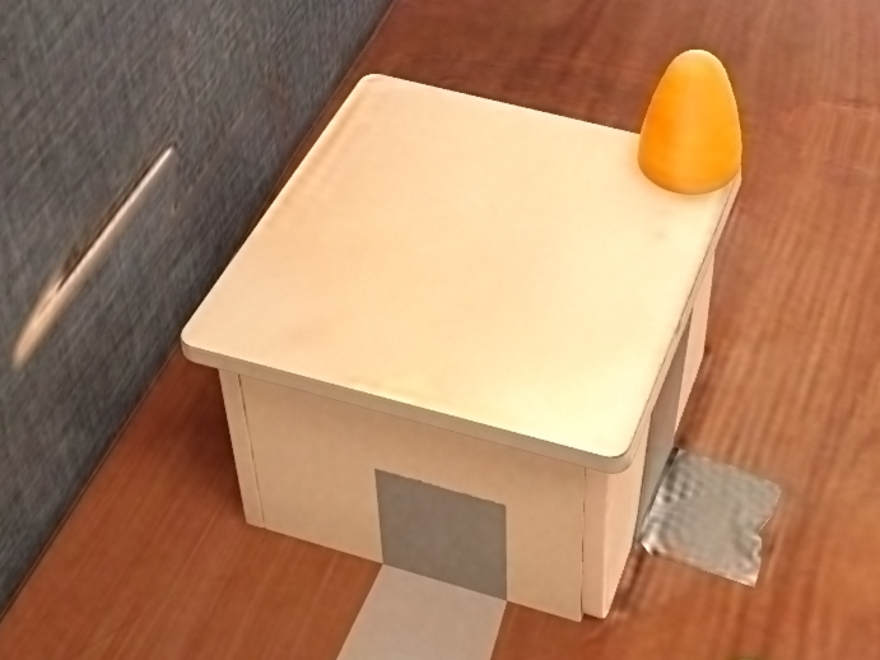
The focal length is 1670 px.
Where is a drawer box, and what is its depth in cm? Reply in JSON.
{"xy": [475, 431], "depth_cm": 49.4}
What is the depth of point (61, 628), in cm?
54.6
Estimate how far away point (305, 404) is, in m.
0.526
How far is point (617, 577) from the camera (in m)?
0.559
